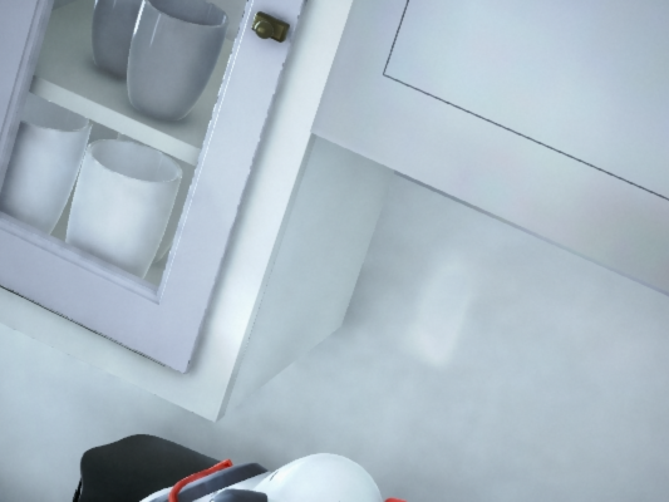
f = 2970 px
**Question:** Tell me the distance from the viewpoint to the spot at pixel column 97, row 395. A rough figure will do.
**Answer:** 3.2 m

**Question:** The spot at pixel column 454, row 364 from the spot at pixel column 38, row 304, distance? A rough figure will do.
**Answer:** 0.5 m

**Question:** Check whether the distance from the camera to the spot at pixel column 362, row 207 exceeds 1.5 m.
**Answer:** yes

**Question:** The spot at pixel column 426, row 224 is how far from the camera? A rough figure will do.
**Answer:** 3.0 m

